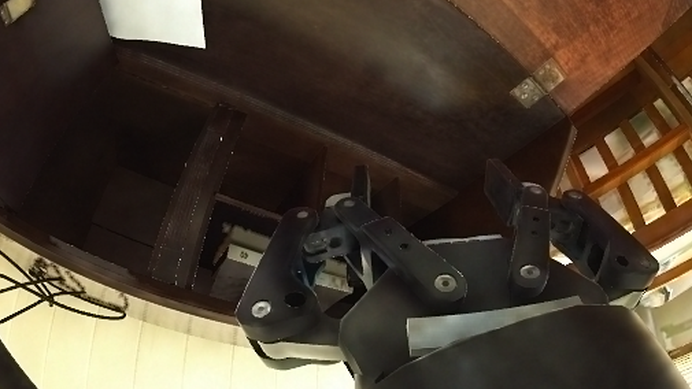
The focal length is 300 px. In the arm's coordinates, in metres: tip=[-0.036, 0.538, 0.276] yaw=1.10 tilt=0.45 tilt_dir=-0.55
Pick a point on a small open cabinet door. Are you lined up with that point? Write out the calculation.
Small open cabinet door: pixel (60, 74)
Going straight down, the gripper lands at: (402, 32)
Gap right in the picture ≈ -0.338 m
Gap up in the picture ≈ 0.074 m (as if seen from straight overhead; perspective puts the point's pixel below the landing spot)
Picture right, in the arm's axes = (cos(yaw), sin(yaw)) = (cos(1.10), sin(1.10)) = (0.454, 0.891)
Picture up, in the arm's axes = (-sin(yaw), cos(yaw)) = (-0.891, 0.454)
Move = gap right × picture right + gap up × picture up = -0.338 × (0.454, 0.891) + 0.074 × (-0.891, 0.454) = (-0.219, -0.268) m
Goal = tip + move = (-0.036, 0.538) + (-0.219, -0.268) = (-0.255, 0.270) m
Distance to move = √((-0.219)² + (-0.268)²) = 0.346 m
Lined up (within 0.02 m)? 0.346 ≥ 0.02, so no
